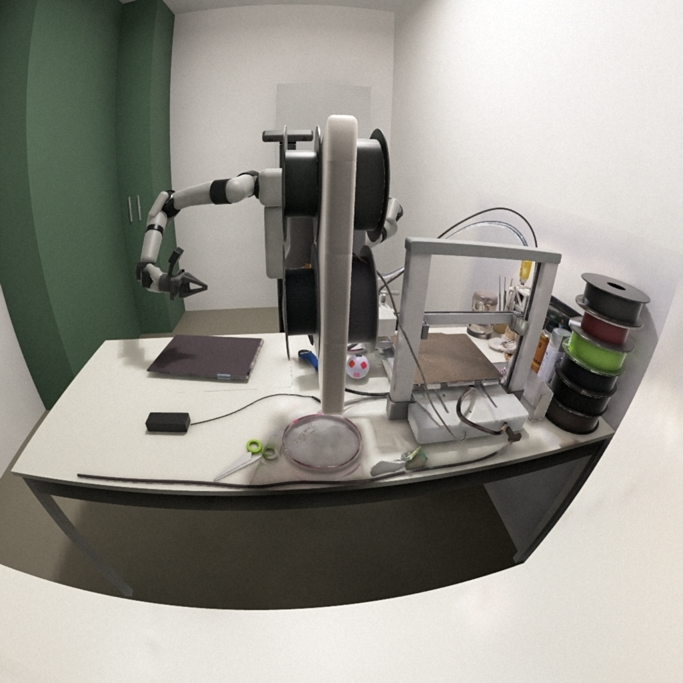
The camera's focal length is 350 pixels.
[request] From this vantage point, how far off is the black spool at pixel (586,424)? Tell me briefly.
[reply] Around 76.3 centimetres.
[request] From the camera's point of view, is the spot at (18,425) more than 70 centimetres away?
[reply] Yes
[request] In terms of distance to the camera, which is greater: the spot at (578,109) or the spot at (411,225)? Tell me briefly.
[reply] The spot at (411,225), I'd say.
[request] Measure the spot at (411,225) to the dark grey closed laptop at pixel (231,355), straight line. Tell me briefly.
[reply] I'd say 185.0 centimetres.
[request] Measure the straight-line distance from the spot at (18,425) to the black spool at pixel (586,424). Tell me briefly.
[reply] I'd say 274.3 centimetres.
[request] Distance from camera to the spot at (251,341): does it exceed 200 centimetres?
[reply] No
